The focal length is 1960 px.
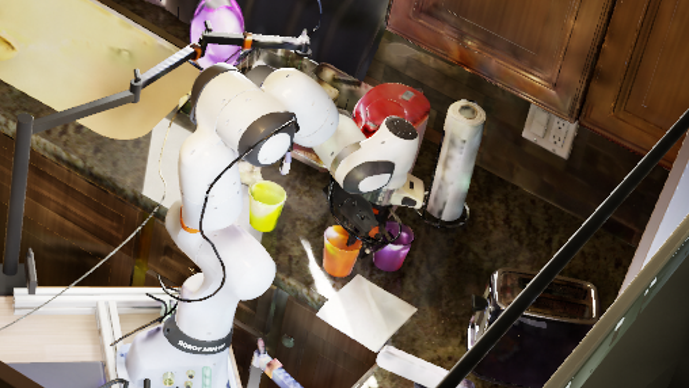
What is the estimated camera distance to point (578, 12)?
3.627 metres

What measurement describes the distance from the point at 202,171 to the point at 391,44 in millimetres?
1092

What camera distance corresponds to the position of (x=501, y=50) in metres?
3.774

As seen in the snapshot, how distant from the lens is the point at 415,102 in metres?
4.139

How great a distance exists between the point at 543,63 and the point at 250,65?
0.960 metres

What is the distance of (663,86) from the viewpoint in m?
3.614

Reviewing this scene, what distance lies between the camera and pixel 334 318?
3.973 meters

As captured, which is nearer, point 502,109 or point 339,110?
point 339,110

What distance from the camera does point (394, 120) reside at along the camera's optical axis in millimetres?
3778

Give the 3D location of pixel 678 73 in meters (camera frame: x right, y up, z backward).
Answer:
(0.612, 0.220, -3.584)

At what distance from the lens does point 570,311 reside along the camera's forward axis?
12.716 feet

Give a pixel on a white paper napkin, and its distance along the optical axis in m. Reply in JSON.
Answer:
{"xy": [349, 311], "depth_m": 3.987}

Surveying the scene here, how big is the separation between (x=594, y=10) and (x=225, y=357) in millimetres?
977

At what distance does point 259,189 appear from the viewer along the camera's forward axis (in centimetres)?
413.5

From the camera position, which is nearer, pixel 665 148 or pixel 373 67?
pixel 665 148

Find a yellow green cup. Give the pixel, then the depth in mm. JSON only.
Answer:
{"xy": [262, 209], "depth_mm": 4082}

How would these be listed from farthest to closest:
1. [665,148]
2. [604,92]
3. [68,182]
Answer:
[68,182]
[604,92]
[665,148]

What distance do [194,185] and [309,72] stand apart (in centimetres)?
106.2

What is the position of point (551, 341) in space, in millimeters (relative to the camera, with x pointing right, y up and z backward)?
(402, -286, -3815)
